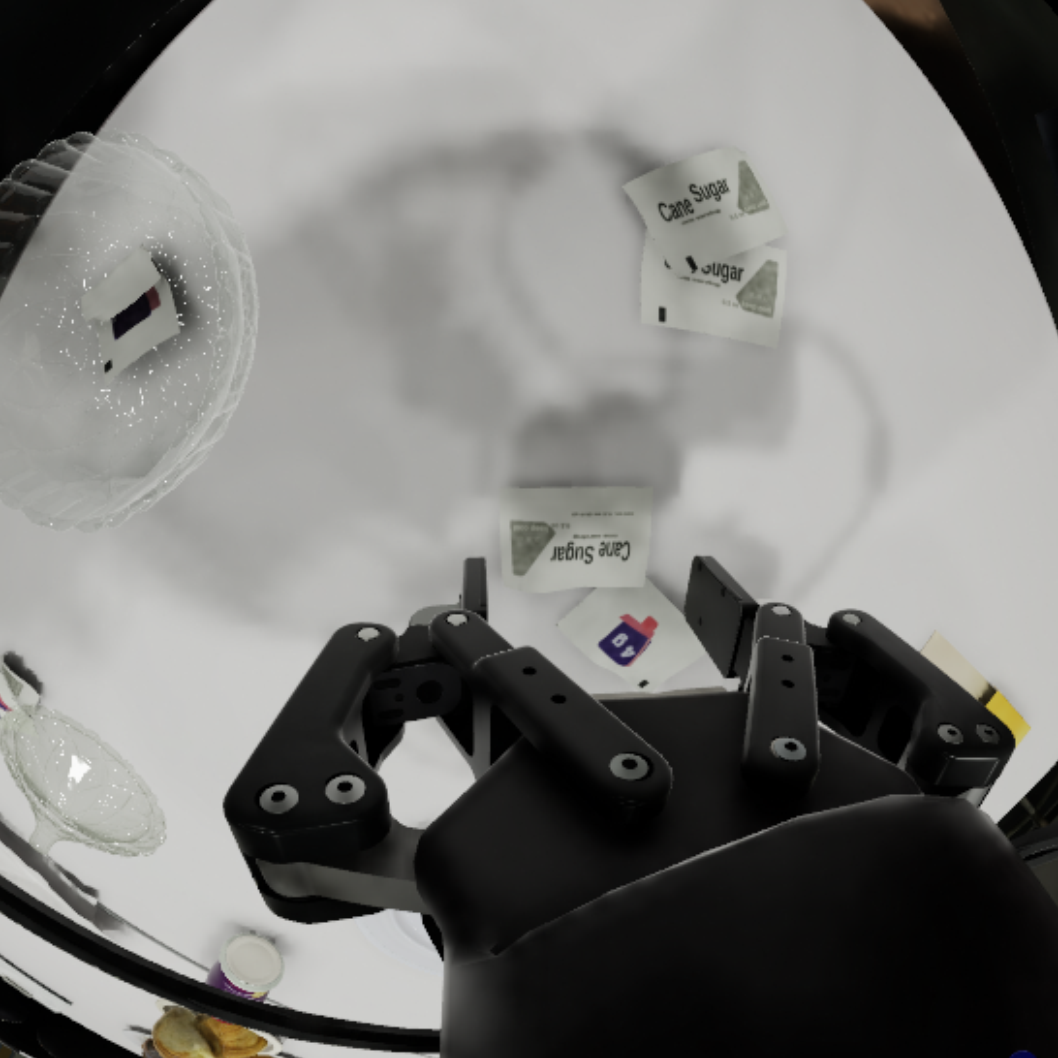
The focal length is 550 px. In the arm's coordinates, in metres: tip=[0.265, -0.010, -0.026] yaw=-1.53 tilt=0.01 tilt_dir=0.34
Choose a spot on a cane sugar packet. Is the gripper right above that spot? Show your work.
Cane sugar packet: pixel (595, 522)
Going straight down, the gripper lands at: (575, 547)
Gap right in the picture ≈ 0.006 m
Gap up in the picture ≈ 0.009 m
Picture right, in the arm's axes = (cos(yaw), sin(yaw)) = (cos(-1.53), sin(-1.53)) = (0.041, -0.999)
Picture up, in the arm's axes = (-sin(yaw), cos(yaw)) = (0.999, 0.041)
Move = gap right × picture right + gap up × picture up = 0.006 × (0.041, -0.999) + 0.009 × (0.999, 0.041) = (0.009, -0.006) m
Goal = tip + move = (0.265, -0.010) + (0.009, -0.006) = (0.274, -0.016) m
Distance to move = √(0.009² + (-0.006)²) = 0.011 m
Lined up (within 0.02 m)? 0.011 < 0.02, so yes
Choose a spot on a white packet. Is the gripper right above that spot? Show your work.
White packet: pixel (630, 626)
Going straight down, the gripper lands at: (575, 547)
Gap right in the picture ≈ 0.023 m
Gap up in the picture ≈ -0.032 m
Picture right, in the arm's axes = (cos(yaw), sin(yaw)) = (cos(-1.53), sin(-1.53)) = (0.041, -0.999)
Picture up, in the arm's axes = (-sin(yaw), cos(yaw)) = (0.999, 0.041)
Move = gap right × picture right + gap up × picture up = 0.023 × (0.041, -0.999) + (-0.032) × (0.999, 0.041) = (-0.031, -0.024) m
Goal = tip + move = (0.265, -0.010) + (-0.031, -0.024) = (0.234, -0.034) m
Distance to move = √((-0.031)² + (-0.024)²) = 0.039 m
Lined up (within 0.02 m)? 0.039 ≥ 0.02, so no
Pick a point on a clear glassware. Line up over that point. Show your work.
Clear glassware: pixel (105, 814)
Going straight down, the gripper lands at: (575, 547)
Gap right in the picture ≈ -0.248 m
Gap up in the picture ≈ -0.155 m
Picture right, in the arm's axes = (cos(yaw), sin(yaw)) = (cos(-1.53), sin(-1.53)) = (0.041, -0.999)
Picture up, in the arm's axes = (-sin(yaw), cos(yaw)) = (0.999, 0.041)
Move = gap right × picture right + gap up × picture up = -0.248 × (0.041, -0.999) + (-0.155) × (0.999, 0.041) = (-0.165, 0.241) m
Goal = tip + move = (0.265, -0.010) + (-0.165, 0.241) = (0.100, 0.231) m
Distance to move = √((-0.165)² + 0.241²) = 0.292 m
Lined up before moving (within 0.02 m)? 0.292 ≥ 0.02, so no
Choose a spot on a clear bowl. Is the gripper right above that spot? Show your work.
Clear bowl: pixel (76, 467)
Going straight down, the gripper lands at: (575, 547)
Gap right in the picture ≈ -0.181 m
Gap up in the picture ≈ 0.040 m
Picture right, in the arm's axes = (cos(yaw), sin(yaw)) = (cos(-1.53), sin(-1.53)) = (0.041, -0.999)
Picture up, in the arm's axes = (-sin(yaw), cos(yaw)) = (0.999, 0.041)
Move = gap right × picture right + gap up × picture up = -0.181 × (0.041, -0.999) + 0.040 × (0.999, 0.041) = (0.033, 0.182) m
Goal = tip + move = (0.265, -0.010) + (0.033, 0.182) = (0.298, 0.172) m
Distance to move = √(0.033² + 0.182²) = 0.185 m
Lined up (within 0.02 m)? 0.185 ≥ 0.02, so no
